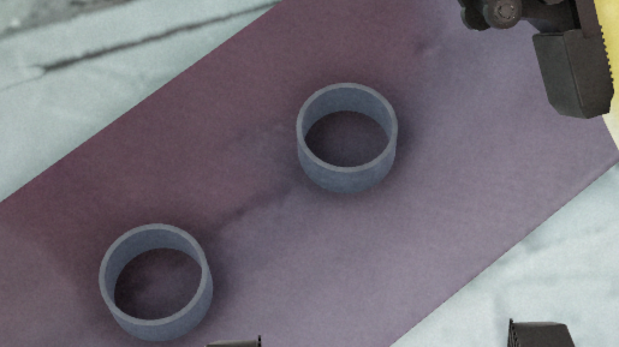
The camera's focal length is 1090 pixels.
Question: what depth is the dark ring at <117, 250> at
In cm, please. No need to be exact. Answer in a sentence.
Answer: It's about 30 centimeters away.

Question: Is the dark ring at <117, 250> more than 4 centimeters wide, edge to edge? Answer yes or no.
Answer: no

